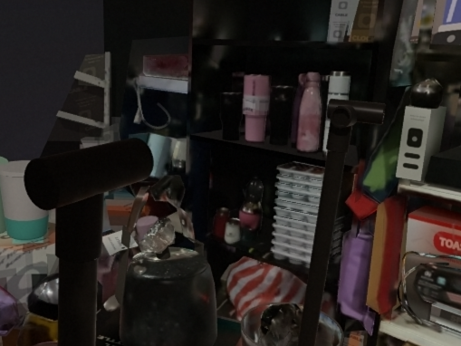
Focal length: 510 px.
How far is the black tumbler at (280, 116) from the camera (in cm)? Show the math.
True size ≈ 20.7 cm
Endpoints: (279, 144), (282, 86)
Size in the image = √((282 − 279)² + (144 − 86)²) = 58 px
Depth = focal length × true size / size in the image = 510 × 20.7 / 58 = 182.0 cm
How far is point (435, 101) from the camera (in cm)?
133.4
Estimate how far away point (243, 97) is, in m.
1.92
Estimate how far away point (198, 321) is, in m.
0.63
